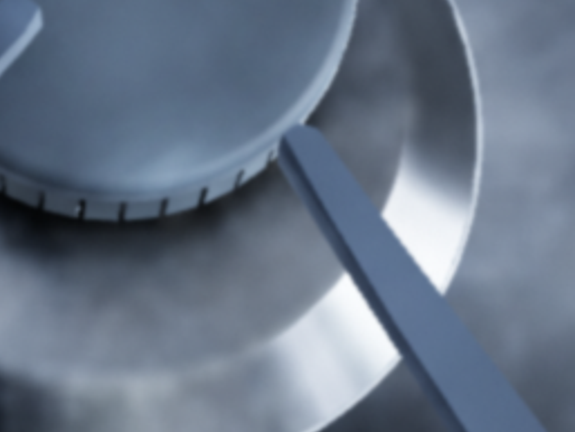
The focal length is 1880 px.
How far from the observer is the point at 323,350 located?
12.33 inches

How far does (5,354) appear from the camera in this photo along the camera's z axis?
0.987 ft

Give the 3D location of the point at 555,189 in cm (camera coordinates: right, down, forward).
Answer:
(4.8, -0.5, 33.5)

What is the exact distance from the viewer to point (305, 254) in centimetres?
31.3

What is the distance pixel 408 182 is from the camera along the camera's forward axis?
0.321m

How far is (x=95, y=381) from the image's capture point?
11.88 inches

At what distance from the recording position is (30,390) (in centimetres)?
30.2

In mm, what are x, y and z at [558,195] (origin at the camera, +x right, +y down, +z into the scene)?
(48, -4, 335)

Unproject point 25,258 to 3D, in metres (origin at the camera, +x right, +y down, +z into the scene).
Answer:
(-0.043, 0.007, 0.306)

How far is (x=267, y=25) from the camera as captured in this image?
0.966 feet

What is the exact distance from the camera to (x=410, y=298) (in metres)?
0.246

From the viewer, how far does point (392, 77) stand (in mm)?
324
